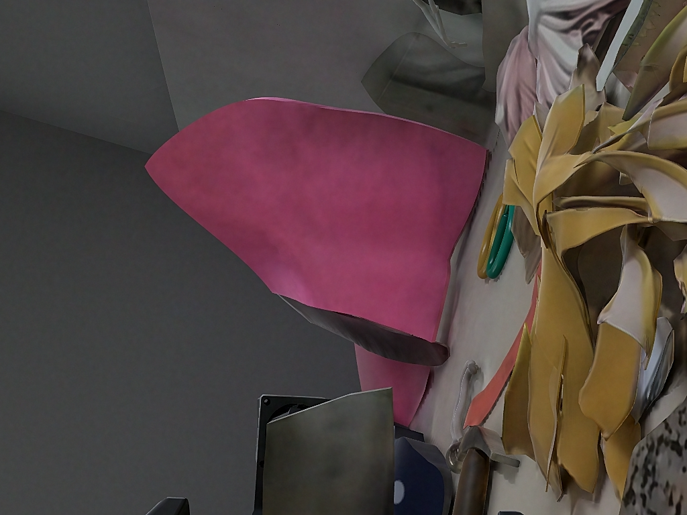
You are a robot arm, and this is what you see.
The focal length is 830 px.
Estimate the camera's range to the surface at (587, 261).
roughly 455 mm

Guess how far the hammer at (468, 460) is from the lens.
roughly 652 mm

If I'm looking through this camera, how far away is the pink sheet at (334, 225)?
roughly 990 mm

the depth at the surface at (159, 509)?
roughly 98 mm

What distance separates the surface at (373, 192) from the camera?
roughly 1059 mm

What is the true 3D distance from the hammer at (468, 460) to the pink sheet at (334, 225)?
roughly 407 mm

